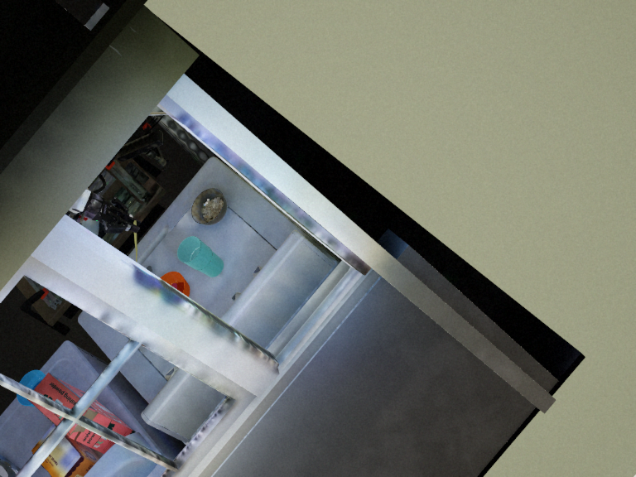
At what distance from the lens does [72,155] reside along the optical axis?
2.977 m

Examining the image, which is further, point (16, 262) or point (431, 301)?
point (431, 301)

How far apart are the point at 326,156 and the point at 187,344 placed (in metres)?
2.104

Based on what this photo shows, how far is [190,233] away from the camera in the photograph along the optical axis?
4400 millimetres

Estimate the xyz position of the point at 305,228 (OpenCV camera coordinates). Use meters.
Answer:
(-0.032, -0.026, 3.546)

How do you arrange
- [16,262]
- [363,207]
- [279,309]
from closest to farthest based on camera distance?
[16,262] < [279,309] < [363,207]

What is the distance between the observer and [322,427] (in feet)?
12.973

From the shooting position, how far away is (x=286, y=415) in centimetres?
383.5

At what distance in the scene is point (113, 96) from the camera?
9.718 ft

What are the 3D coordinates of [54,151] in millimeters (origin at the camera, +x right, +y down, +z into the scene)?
(-554, -182, 2946)

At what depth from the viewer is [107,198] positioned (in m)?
4.939

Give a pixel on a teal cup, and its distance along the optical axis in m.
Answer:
[193, 248], 4.245 m

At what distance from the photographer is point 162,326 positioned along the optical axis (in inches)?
134.42

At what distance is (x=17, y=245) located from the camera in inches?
118.59

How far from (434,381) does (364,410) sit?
0.255 metres

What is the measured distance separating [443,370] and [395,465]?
0.344m

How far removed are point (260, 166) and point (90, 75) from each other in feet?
1.807

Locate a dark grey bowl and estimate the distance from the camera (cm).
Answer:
(198,208), 437.3 cm

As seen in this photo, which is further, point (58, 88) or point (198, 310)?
point (198, 310)
